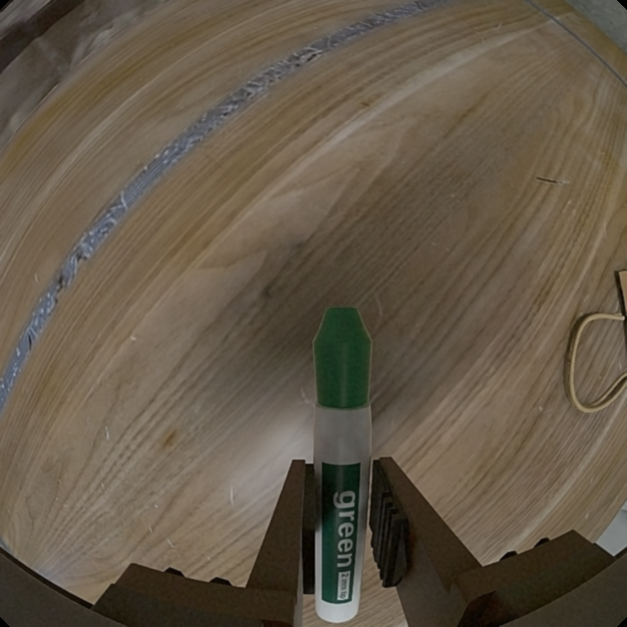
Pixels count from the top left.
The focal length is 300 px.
Of the two, point [460, 102] and the brown paper bag @ [573, 344], which one is farther back?
[a] the brown paper bag @ [573, 344] [b] point [460, 102]

[b] point [460, 102]

Of the two, point [108, 486] and point [360, 7], which one is farther back?
[a] point [360, 7] [b] point [108, 486]

[a] point [360, 7]

What's the spatial distance between the brown paper bag @ [573, 344] and point [250, 246]?
[a] 0.09 m [b] 0.20 m

[b] 0.20 m

what depth is point [250, 246] at
[a] 0.07 m [b] 0.16 m

[b] 0.16 m

